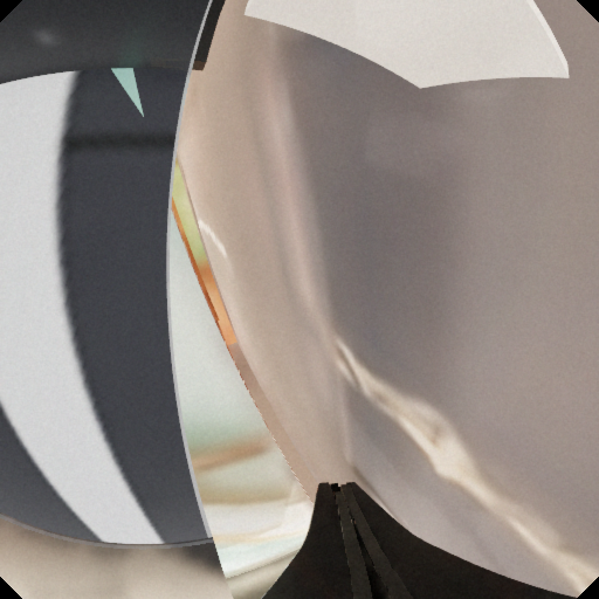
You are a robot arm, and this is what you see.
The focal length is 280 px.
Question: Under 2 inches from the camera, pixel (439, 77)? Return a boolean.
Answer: True

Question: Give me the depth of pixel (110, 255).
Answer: 1.6 inches.

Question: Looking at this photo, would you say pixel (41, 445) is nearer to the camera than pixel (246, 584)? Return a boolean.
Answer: True

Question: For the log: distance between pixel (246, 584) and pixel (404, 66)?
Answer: 9.5 inches.

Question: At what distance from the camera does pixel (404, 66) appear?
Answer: 1.0 inches.

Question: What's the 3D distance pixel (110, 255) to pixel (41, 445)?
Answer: 2.2 inches.

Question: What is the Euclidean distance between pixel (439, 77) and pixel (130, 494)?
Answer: 4.7 inches.

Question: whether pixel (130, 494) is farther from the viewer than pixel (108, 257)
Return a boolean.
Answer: True

